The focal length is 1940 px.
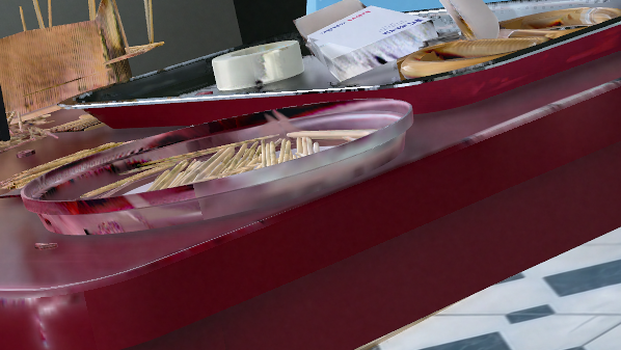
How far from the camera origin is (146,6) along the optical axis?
1237 millimetres

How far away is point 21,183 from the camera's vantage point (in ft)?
2.85

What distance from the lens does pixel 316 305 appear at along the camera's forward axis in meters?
0.70

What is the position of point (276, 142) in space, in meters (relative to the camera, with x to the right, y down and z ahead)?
(-0.014, -0.013, 0.807)

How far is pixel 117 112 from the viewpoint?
0.97 m

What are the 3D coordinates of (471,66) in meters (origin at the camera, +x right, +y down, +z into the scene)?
(0.067, -0.045, 0.801)

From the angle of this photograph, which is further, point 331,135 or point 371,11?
point 371,11

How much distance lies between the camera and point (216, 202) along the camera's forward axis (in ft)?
2.24

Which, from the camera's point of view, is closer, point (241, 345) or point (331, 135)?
point (241, 345)

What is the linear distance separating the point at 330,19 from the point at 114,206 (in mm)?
411

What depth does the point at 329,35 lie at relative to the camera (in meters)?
1.03

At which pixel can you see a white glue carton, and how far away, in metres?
(342, 49), 0.979 metres

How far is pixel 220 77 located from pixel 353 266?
340 mm

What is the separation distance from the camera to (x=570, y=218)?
78.9 centimetres

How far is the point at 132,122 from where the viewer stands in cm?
97.6

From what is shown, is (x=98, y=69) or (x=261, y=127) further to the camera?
(x=98, y=69)

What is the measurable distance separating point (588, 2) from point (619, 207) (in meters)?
0.19

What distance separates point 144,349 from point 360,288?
101 mm
